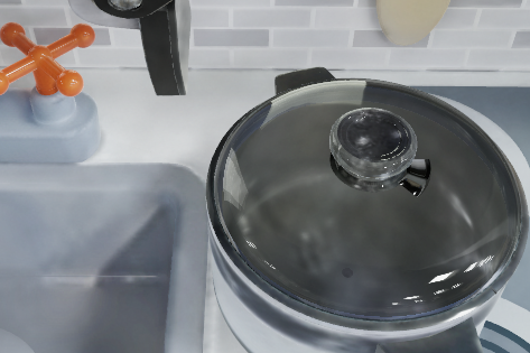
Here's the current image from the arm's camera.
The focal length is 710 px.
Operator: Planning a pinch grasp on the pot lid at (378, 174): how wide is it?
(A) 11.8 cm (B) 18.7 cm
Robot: A
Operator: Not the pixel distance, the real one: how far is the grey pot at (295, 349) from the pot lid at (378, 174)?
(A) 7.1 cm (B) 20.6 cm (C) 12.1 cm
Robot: A
